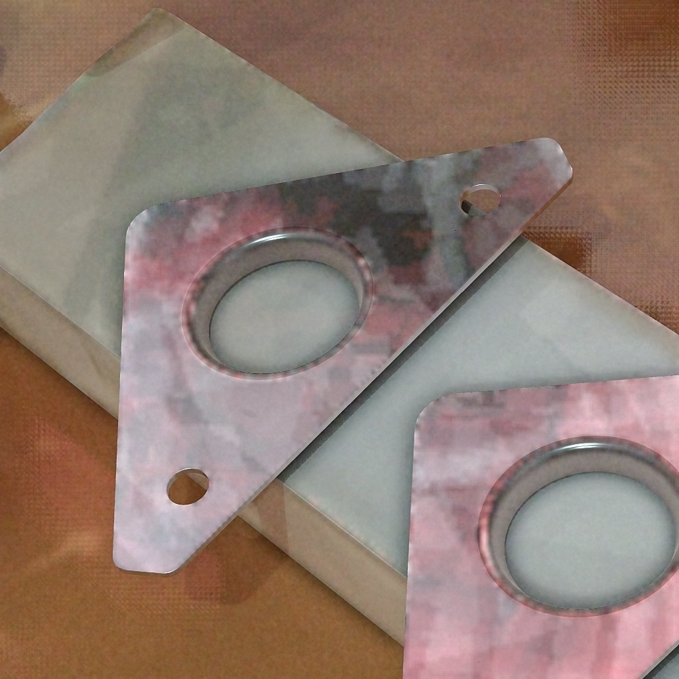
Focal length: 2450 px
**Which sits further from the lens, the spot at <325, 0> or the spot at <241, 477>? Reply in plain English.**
The spot at <325, 0> is farther.

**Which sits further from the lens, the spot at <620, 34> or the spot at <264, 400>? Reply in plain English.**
The spot at <620, 34> is farther.

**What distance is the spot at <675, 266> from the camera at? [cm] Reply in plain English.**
Approximately 59.2 cm.

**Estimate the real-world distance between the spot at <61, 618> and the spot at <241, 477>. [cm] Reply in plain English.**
Close to 7.2 cm.

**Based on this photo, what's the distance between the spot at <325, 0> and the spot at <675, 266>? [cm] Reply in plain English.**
Estimated: 14.3 cm.

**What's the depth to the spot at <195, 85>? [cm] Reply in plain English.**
Somewhere near 60.9 cm.

